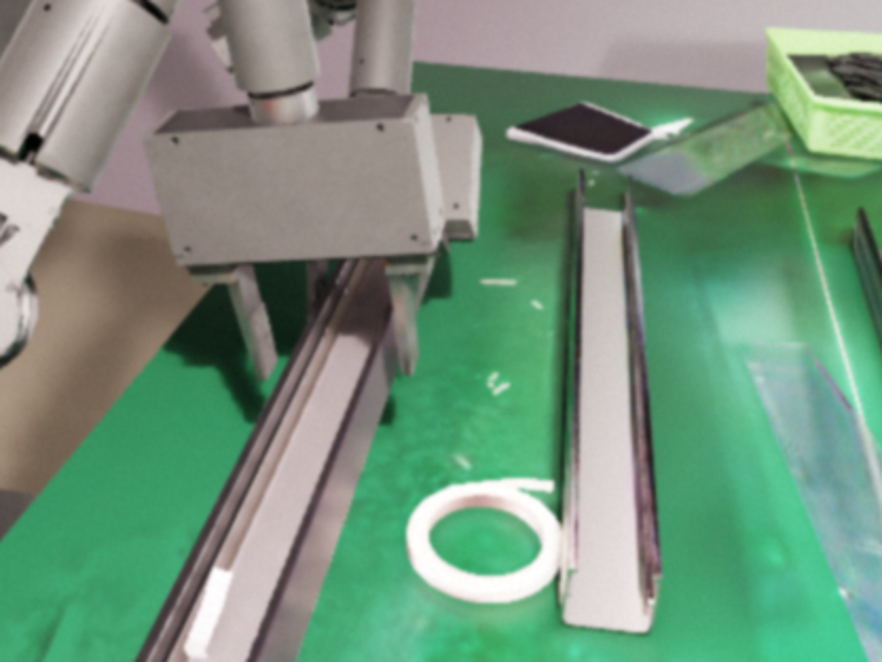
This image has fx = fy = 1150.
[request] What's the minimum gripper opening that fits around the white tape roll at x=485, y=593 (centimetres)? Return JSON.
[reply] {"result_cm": 10.3}
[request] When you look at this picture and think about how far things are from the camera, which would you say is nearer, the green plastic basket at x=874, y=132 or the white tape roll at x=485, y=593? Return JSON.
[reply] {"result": "white tape roll"}
